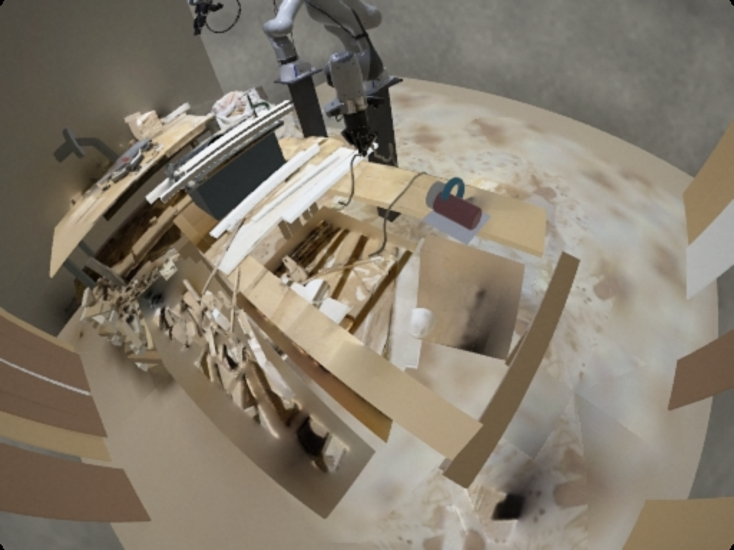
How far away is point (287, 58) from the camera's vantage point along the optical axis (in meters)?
1.43

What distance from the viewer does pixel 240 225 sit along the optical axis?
3.753ft

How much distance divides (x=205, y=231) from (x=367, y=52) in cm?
94.0

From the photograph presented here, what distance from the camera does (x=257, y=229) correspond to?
1.12 metres

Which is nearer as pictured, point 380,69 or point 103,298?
point 380,69

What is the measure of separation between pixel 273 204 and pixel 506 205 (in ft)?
2.90

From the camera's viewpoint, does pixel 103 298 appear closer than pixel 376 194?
No

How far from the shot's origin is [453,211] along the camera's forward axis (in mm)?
938

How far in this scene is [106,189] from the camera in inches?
60.06

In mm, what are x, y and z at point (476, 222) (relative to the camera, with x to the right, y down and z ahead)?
(347, -166, 942)

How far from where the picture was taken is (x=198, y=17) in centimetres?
104.0

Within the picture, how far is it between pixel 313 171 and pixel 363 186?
0.25 metres

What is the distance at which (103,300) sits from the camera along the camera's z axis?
1.51 meters

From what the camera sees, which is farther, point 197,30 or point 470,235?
point 197,30

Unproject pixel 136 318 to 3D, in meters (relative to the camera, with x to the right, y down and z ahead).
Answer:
(-1.252, 0.238, 1.376)

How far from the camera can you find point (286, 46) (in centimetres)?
137.4

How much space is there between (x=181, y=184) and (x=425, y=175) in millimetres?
942
